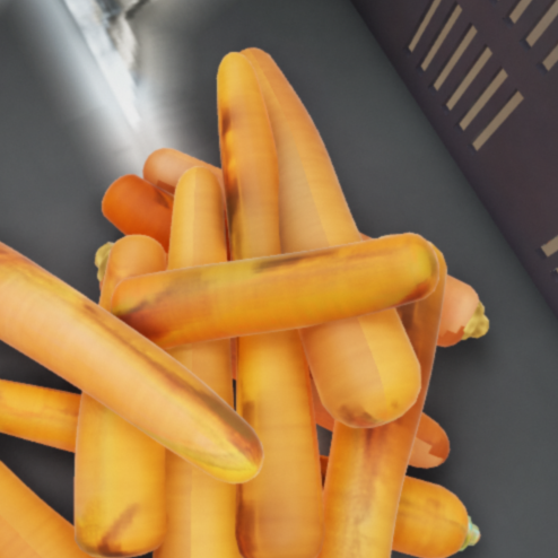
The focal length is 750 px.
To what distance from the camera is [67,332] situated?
287 millimetres

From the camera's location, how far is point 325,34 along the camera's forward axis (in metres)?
0.45

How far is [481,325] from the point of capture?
1.224ft

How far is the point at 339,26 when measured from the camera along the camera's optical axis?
45.0cm

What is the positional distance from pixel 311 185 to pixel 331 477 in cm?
12.6

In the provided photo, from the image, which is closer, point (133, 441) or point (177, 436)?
point (177, 436)

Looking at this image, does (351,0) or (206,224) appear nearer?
(206,224)

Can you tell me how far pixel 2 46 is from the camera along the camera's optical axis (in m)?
0.41

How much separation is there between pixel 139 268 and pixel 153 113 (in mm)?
127

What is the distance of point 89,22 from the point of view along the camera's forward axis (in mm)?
424

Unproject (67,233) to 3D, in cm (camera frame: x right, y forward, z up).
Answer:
(-10.9, 38.5, 2.4)

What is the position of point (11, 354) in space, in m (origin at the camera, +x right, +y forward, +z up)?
(-0.129, 0.361, -0.036)

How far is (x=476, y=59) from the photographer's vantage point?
380mm

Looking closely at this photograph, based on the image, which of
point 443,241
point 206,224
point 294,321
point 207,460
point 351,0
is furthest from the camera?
point 351,0

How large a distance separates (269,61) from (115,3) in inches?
4.12

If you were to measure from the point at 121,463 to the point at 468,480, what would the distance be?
0.588ft

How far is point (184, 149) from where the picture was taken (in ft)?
1.34
